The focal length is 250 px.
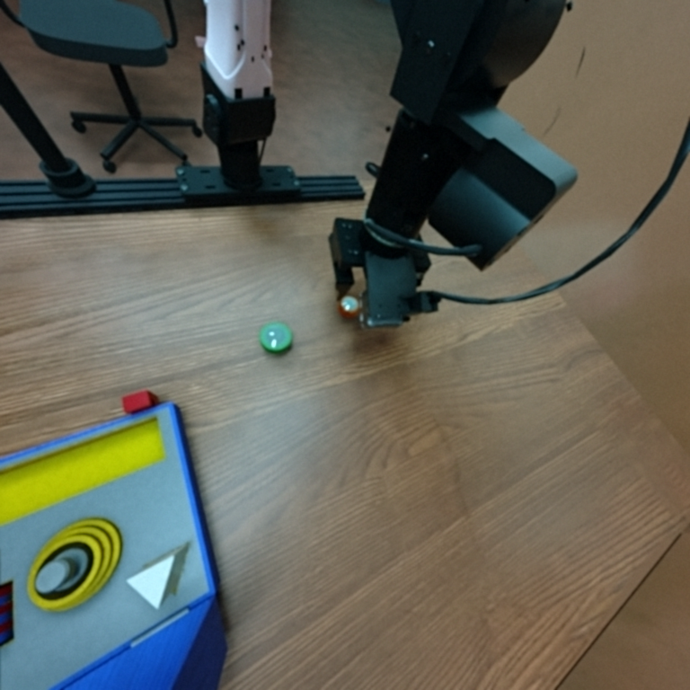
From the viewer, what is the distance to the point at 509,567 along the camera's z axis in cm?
30.7

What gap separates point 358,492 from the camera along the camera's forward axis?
303 mm

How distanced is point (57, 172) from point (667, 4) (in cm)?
89.3

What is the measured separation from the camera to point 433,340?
43.0 cm

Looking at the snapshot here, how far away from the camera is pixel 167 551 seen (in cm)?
22.4

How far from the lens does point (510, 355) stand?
1.498 feet

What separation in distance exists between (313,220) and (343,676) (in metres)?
0.61

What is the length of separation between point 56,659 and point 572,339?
0.79 meters

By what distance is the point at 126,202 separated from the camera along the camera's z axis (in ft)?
1.26

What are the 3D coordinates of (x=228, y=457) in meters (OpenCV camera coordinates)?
(-0.132, 0.128, 0.288)

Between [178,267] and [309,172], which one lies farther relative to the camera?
[309,172]

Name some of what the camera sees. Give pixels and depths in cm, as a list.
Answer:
- lens [272,331]: 33.3 cm
- prism [157,573]: 19.2 cm
- stepped yellow ring [84,524]: 21.5 cm

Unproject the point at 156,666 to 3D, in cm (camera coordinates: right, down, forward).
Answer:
(-14.4, 24.6, 19.4)

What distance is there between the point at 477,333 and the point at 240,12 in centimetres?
50.6

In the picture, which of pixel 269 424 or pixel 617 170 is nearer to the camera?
pixel 269 424

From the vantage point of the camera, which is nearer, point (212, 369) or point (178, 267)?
point (212, 369)

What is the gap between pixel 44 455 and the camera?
0.764 feet

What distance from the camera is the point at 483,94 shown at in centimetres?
17.7
